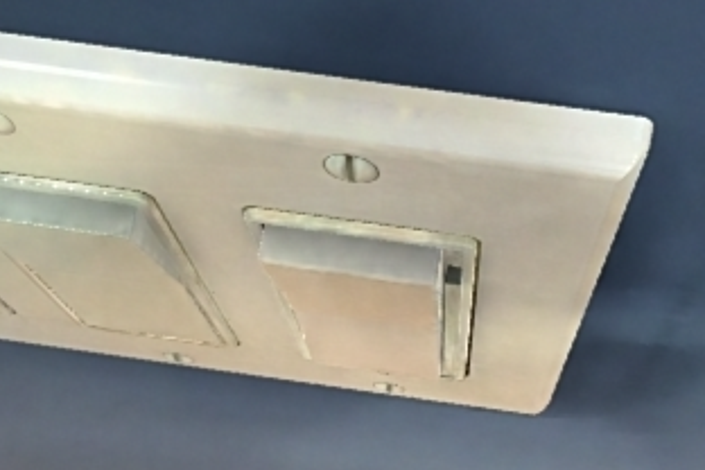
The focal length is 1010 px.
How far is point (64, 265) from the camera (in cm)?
16.6
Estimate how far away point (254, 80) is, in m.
0.117
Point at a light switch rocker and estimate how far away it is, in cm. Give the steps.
Location: (358, 301)
Edge pixels: (282, 292), (440, 314)
Size in pixels = √((440 − 282)² + (314 − 292)²) = 160 px
Real size ≈ 2.5 cm
Distance = focal length × real size ÷ size in pixels = 1010 × 2.5 ÷ 160 = 15.8 cm
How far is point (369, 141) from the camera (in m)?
0.118
